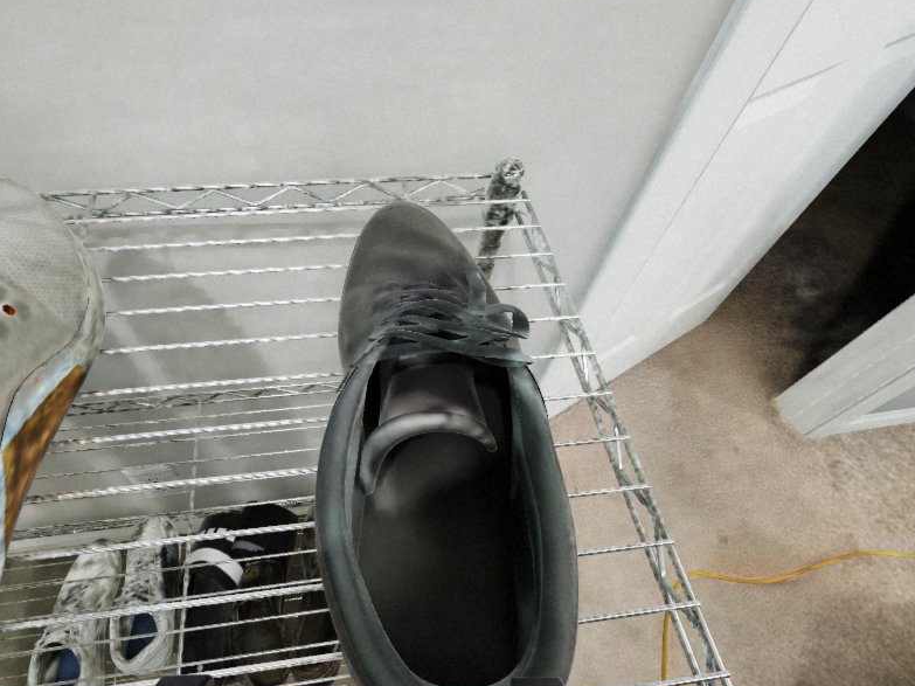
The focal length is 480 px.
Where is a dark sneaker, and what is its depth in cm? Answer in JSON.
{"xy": [439, 380], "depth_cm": 20.2}
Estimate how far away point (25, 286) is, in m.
0.243
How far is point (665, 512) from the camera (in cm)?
117.7
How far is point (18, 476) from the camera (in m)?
0.223
